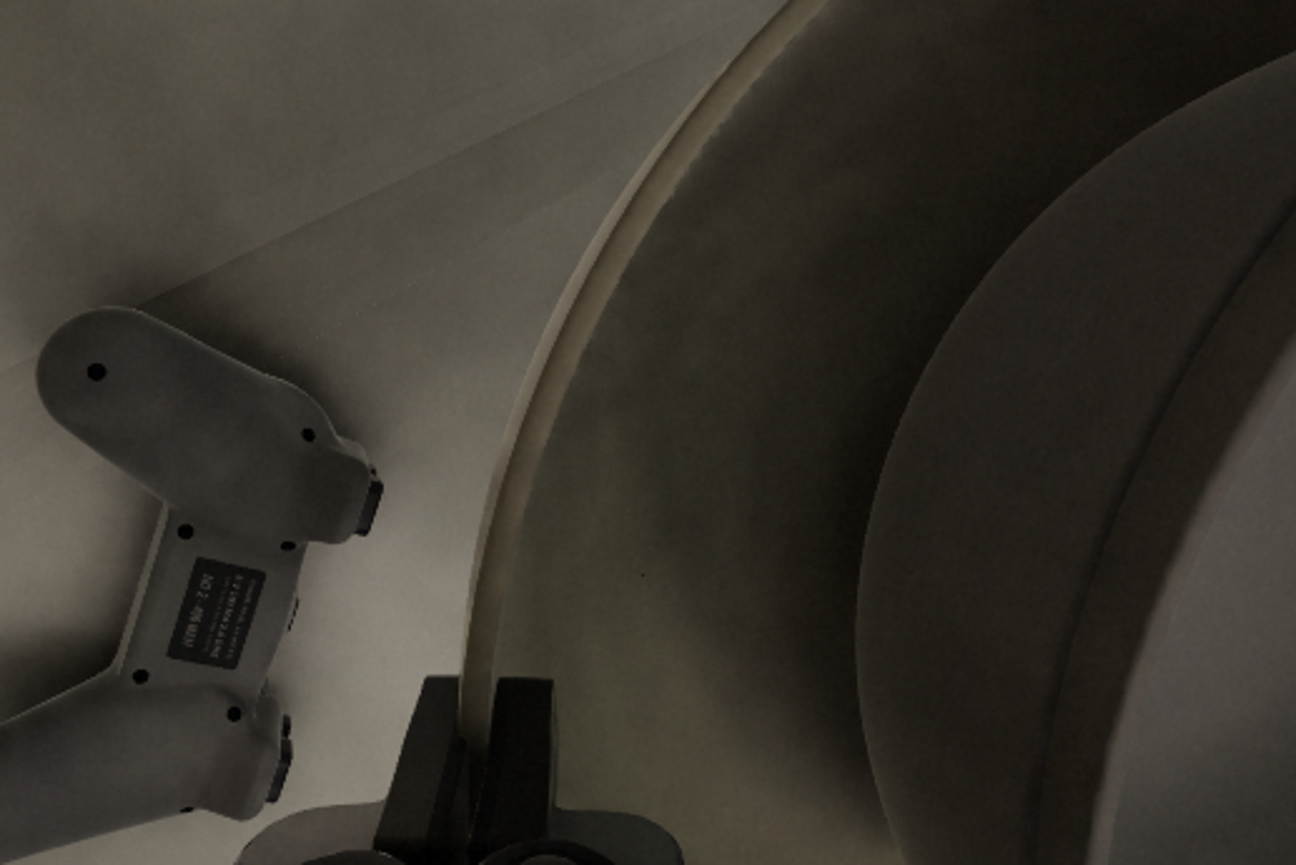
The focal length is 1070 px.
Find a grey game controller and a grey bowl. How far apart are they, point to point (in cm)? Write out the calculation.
Grey game controller: at (274, 490), depth ≈ 28.3 cm
Grey bowl: at (1044, 404), depth ≈ 11.2 cm
Offset across the image ≈ 12.8 cm
Depth offset = 28.3 - 11.2 = 17.1 cm
Straight-line distance = √(offset across the image² + depth offset²) = √(12.8² + 17.1²) = 21.4 cm
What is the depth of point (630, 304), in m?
0.148
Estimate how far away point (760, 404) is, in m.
0.164
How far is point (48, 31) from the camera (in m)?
0.275
